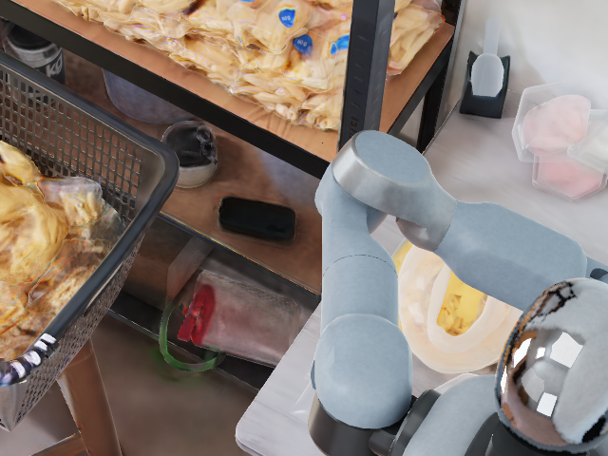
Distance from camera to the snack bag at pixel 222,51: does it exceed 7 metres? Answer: Nope
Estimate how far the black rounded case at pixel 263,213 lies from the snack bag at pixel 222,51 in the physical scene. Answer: Around 0.41 metres
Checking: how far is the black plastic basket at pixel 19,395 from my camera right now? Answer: Around 3.23 metres
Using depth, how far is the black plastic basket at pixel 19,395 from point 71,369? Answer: Around 0.33 metres
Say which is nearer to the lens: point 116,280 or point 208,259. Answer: Point 116,280
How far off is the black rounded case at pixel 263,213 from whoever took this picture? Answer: Around 3.55 metres
